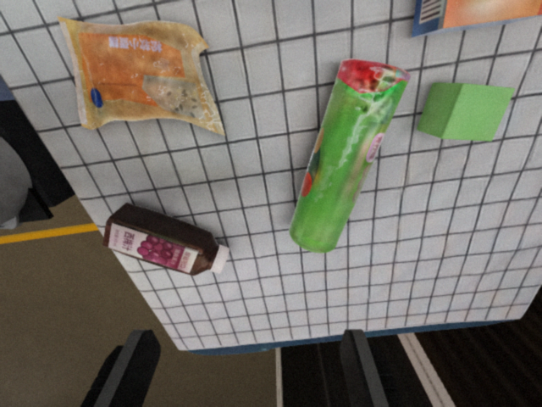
dist the green cube at pixel [455, 119] to the orange food packet at pixel [113, 77] (cm) = 34.3
the green cylindrical snack can at pixel [343, 136] distance from lens (cm) = 22.5
camera-to-orange food packet at pixel [113, 77] distance (cm) = 22.9
pixel [244, 330] z distance from camera (cm) = 46.9
